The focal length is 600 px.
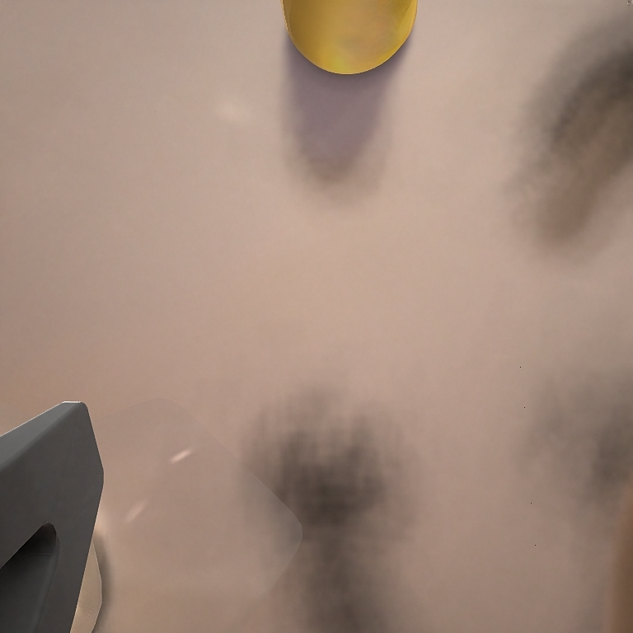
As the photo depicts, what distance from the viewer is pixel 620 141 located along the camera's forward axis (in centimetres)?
30.0

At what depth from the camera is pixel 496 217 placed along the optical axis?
294 millimetres

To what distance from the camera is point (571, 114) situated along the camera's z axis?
0.303m

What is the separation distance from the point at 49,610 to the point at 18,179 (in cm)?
27.7

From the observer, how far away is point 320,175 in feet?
0.976

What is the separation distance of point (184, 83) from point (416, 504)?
9.20 inches

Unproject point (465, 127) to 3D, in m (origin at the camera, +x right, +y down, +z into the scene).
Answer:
(0.074, -0.095, 0.302)

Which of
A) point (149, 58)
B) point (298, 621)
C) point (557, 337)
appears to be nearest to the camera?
point (298, 621)

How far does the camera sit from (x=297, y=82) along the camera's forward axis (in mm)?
306

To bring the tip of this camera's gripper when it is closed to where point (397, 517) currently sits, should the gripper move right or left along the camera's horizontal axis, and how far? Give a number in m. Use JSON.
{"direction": "right", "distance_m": 0.028}

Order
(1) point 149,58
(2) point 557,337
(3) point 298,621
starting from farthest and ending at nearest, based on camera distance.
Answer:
(1) point 149,58 > (2) point 557,337 > (3) point 298,621

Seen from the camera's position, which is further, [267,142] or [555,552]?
[267,142]

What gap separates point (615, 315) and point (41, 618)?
281mm

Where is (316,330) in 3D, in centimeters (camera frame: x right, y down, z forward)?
(0.0, 0.6, 28.5)

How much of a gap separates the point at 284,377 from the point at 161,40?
0.184m

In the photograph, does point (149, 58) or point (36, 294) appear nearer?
point (36, 294)

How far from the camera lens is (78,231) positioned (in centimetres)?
29.3

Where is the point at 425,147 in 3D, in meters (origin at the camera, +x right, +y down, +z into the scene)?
(0.054, -0.084, 0.300)

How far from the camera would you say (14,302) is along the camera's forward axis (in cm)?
28.7

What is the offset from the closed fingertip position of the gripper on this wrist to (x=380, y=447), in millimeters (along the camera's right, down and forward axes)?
(21, 45, 196)

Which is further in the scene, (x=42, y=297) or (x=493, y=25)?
(x=493, y=25)

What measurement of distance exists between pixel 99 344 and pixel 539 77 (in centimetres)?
25.4

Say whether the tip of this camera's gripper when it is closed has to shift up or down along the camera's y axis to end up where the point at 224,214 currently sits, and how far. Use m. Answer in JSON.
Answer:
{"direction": "up", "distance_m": 0.065}

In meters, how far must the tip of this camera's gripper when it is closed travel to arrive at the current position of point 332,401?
0.201

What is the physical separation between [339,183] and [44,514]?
0.251 metres

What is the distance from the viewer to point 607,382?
0.920 feet

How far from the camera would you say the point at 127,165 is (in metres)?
0.299
